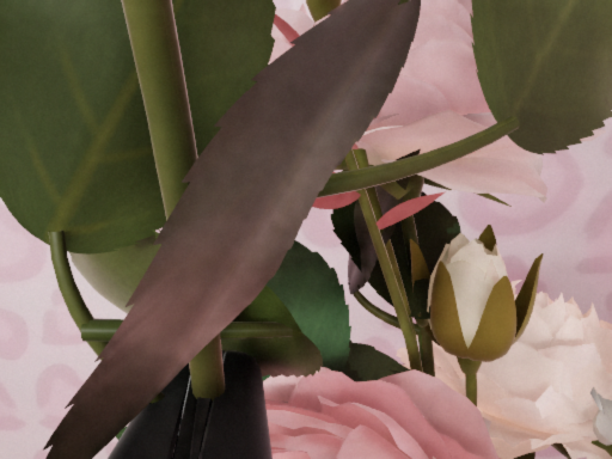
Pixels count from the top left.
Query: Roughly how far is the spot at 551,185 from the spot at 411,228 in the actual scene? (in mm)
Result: 288
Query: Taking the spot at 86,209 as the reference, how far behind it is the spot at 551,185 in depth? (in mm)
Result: 340
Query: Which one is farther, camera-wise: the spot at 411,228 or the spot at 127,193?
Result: spot at 411,228
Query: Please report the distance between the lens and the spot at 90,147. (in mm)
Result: 80
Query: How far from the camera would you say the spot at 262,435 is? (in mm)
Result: 77
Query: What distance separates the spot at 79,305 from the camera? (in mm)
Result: 77
